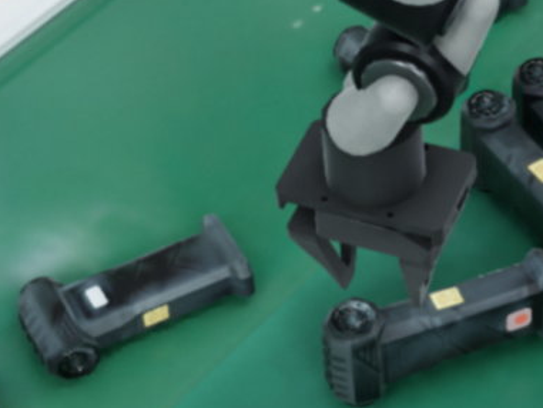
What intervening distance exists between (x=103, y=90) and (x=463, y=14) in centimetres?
57.8

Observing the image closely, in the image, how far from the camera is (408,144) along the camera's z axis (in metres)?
1.148

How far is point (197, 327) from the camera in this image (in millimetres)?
1419

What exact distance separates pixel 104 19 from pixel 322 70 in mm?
189

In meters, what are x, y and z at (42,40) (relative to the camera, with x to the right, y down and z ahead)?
(-0.182, -0.129, 1.636)

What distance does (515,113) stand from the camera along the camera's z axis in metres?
1.422

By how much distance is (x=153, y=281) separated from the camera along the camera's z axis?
1.408 m

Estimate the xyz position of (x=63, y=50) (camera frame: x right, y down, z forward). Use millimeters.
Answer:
(-164, -121, 1626)

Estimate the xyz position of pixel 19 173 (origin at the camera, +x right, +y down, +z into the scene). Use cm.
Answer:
(-18.8, -2.3, 153.6)

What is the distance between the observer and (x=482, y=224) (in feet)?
4.721

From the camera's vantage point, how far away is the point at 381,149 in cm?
114.0

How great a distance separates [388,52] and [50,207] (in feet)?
1.597

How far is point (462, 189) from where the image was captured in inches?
46.42

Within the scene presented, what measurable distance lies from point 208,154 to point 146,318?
0.588 feet

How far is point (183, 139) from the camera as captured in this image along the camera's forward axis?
5.074 ft

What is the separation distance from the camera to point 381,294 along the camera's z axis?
1402 millimetres
